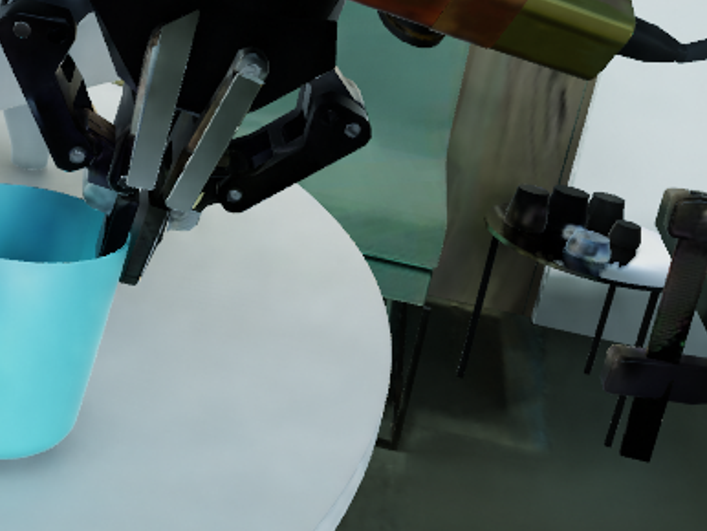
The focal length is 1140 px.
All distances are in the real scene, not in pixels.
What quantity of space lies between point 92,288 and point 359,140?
0.105 meters

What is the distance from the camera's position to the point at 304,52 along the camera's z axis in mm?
368

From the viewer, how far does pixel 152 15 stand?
0.352 m

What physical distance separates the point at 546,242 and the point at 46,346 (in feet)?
5.984

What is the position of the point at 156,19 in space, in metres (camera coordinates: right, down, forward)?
(-0.061, -0.077, 0.352)

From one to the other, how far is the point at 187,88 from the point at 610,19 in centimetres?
14.8

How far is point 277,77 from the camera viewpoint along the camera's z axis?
1.223 feet

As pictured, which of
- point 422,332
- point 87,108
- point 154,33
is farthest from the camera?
point 422,332

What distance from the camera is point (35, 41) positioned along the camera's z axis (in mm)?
347

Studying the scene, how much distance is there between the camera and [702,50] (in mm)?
310

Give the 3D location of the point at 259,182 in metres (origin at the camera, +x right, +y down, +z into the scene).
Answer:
(-0.033, -0.029, 0.395)

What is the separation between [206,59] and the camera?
363 millimetres

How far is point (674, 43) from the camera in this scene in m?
0.307

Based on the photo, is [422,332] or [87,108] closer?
[87,108]

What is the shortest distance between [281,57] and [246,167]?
0.180 feet

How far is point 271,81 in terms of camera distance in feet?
1.224

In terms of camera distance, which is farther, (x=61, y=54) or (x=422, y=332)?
(x=422, y=332)
